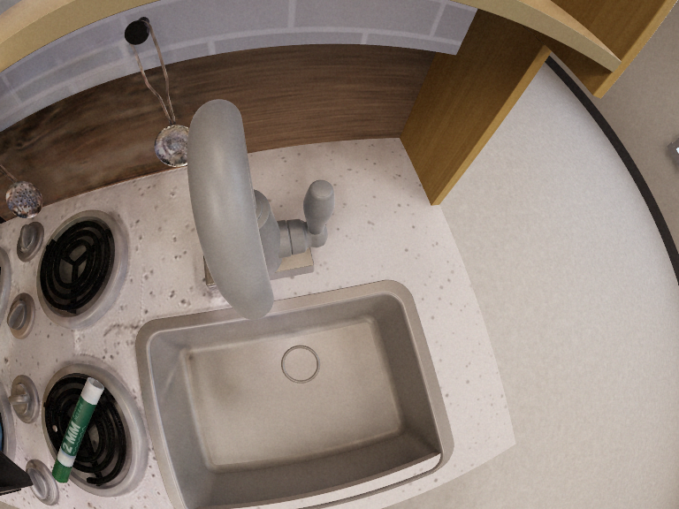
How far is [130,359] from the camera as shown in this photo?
21.1cm

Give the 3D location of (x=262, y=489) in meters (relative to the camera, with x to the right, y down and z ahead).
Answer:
(-0.072, 0.219, 0.210)

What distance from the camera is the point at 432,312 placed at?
0.889 feet

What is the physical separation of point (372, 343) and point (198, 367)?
193 millimetres

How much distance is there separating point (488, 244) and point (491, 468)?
0.826 m

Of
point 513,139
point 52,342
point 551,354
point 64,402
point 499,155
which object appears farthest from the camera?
point 513,139

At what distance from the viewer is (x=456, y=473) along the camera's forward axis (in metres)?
0.211

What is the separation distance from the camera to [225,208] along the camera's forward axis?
0.077 meters

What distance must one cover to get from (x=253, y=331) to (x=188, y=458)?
148 millimetres

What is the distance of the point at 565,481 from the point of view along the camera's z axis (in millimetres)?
699

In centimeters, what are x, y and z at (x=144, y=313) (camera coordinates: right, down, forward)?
(-17.9, 5.4, 23.0)

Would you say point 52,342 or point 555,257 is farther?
point 555,257

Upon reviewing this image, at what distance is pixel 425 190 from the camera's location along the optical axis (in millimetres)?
323

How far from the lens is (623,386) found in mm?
887

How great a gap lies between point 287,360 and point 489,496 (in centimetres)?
97.6

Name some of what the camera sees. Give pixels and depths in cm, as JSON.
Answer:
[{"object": "tap lever", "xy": [316, 193], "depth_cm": 18.3}, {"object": "silver slotted ladle", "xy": [17, 208], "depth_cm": 17.8}, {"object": "green marker", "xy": [71, 444], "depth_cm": 13.9}, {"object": "tap spout", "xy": [240, 236], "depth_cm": 8.1}, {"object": "stove knob", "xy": [19, 312], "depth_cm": 18.6}]

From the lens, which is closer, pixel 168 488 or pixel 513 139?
pixel 168 488

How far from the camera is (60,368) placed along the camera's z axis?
189 mm
